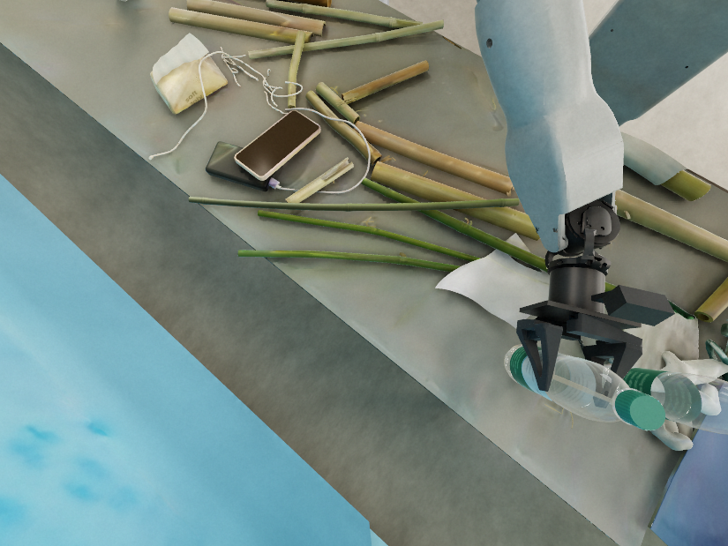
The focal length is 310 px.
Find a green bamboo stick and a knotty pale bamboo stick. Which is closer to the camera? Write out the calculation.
Green bamboo stick: at (345, 226), depth ≈ 57.6 cm
Knotty pale bamboo stick: at (320, 9), depth ≈ 69.6 cm
Depths: 57.6 < 69.6
Answer: green bamboo stick
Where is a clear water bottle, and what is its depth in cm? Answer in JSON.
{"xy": [595, 401], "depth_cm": 30.9}
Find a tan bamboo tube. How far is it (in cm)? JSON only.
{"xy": [479, 174], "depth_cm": 58.7}
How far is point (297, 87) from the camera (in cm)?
66.8
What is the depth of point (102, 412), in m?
0.715
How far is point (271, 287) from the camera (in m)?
1.390
